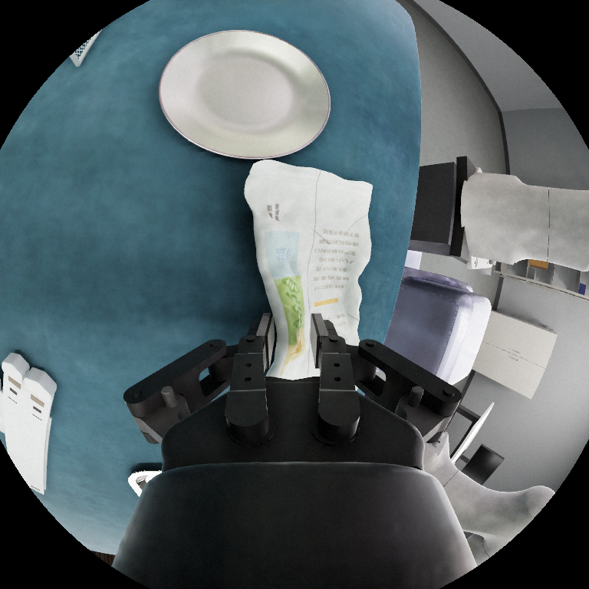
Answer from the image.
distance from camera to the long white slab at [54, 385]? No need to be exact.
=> around 10 centimetres
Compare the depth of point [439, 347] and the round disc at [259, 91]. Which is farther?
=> point [439, 347]
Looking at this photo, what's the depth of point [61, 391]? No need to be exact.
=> around 11 centimetres
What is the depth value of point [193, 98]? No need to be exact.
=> around 11 centimetres
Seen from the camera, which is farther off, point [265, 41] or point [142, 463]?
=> point [142, 463]
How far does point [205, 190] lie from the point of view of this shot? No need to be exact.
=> around 14 centimetres
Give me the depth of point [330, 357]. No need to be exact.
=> around 9 centimetres
